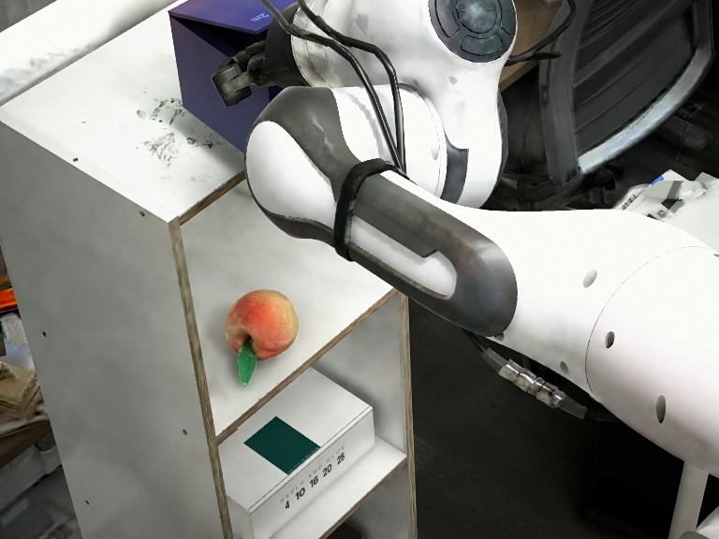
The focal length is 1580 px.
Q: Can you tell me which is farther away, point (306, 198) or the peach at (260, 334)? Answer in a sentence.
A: Of point (306, 198) and the peach at (260, 334), the one with the larger depth is the peach at (260, 334).
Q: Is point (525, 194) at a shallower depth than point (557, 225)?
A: nope
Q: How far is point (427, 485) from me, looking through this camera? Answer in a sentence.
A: The camera sees point (427, 485) at a depth of 2.92 metres.
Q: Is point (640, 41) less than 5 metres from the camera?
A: yep
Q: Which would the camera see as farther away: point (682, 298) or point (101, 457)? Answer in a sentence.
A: Between point (682, 298) and point (101, 457), the one lying at greater depth is point (101, 457).
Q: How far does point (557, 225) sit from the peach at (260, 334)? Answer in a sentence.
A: The distance separating the peach at (260, 334) and point (557, 225) is roughly 0.74 metres.
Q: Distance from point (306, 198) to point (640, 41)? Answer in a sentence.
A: In the real scene, point (640, 41) and point (306, 198) are separated by 1.96 metres, point to point.
